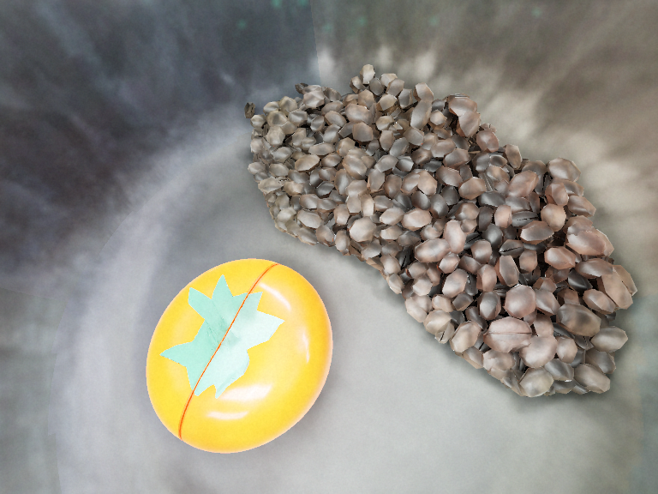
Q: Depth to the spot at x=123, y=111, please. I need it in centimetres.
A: The camera is 13.2 cm from the spot at x=123, y=111.
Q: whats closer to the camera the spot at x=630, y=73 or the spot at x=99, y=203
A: Pretty sure it's the spot at x=630, y=73.
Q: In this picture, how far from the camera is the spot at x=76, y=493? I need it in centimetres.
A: 9.9 cm.
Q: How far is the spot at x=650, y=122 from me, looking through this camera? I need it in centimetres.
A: 9.0 cm from the camera.
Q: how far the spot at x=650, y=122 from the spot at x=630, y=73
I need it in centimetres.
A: Just about 1.6 cm.
